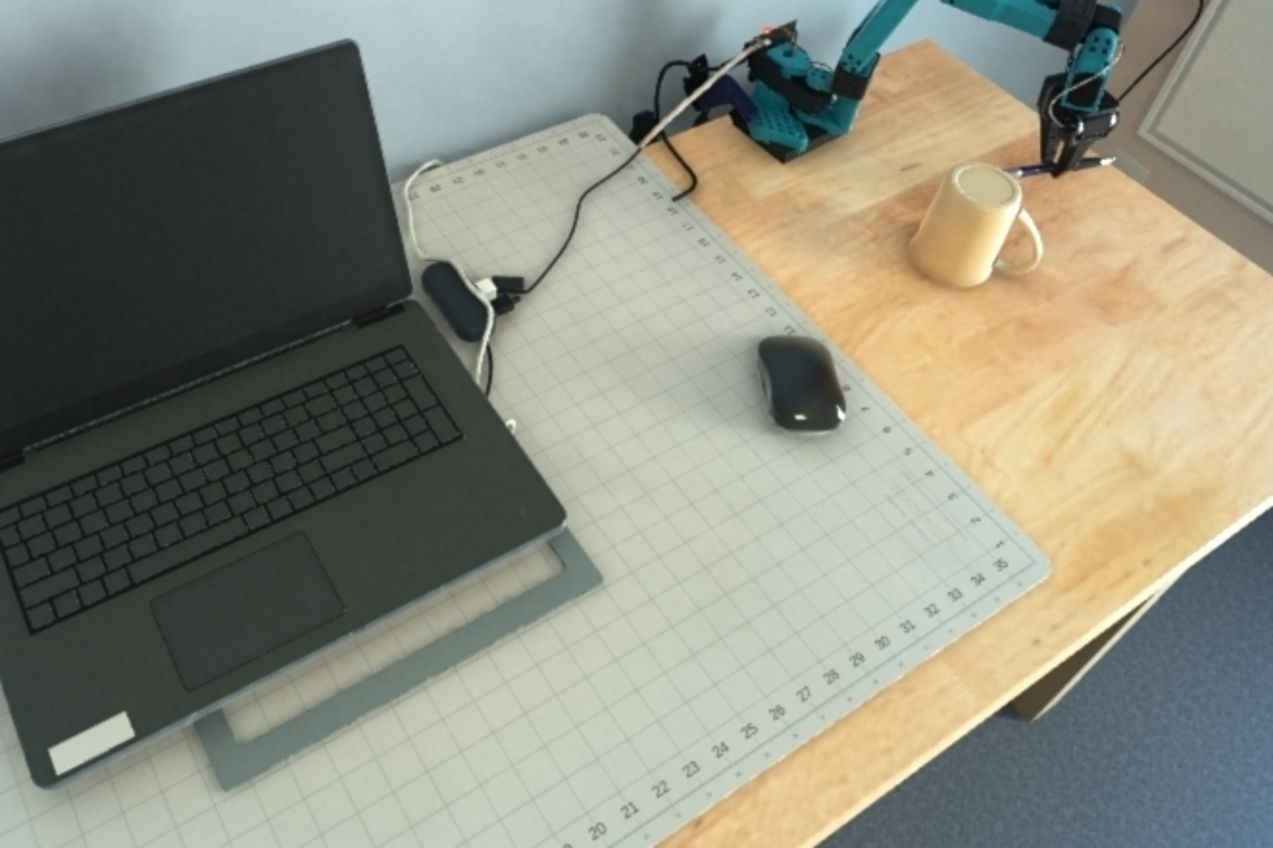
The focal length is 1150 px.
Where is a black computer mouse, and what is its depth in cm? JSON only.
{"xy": [795, 362], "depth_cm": 97.0}
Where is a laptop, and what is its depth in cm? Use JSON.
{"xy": [206, 224], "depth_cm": 86.0}
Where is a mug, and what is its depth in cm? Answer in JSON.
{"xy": [972, 195], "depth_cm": 104.2}
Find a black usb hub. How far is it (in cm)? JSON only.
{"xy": [464, 324], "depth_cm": 99.5}
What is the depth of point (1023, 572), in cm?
88.8
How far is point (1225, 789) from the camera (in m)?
1.53
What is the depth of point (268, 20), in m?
0.96
